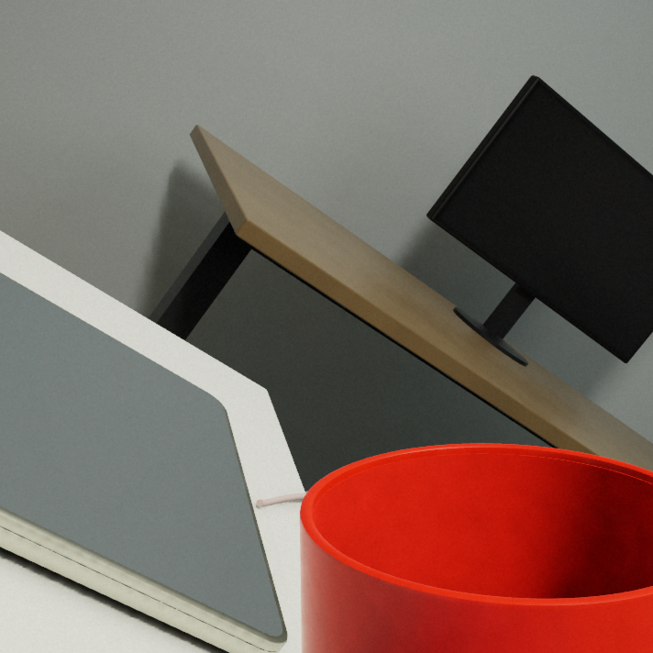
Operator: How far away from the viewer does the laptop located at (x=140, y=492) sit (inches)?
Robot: About 15.4 in.
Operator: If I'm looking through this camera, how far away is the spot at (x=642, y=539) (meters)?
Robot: About 0.178 m.
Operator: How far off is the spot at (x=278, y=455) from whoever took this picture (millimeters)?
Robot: About 586 mm.
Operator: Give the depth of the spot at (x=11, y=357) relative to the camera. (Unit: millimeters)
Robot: About 422 mm.
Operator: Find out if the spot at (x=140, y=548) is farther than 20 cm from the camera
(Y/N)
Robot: Y.
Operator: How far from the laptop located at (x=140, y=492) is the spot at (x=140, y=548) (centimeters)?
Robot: About 4.0 cm.
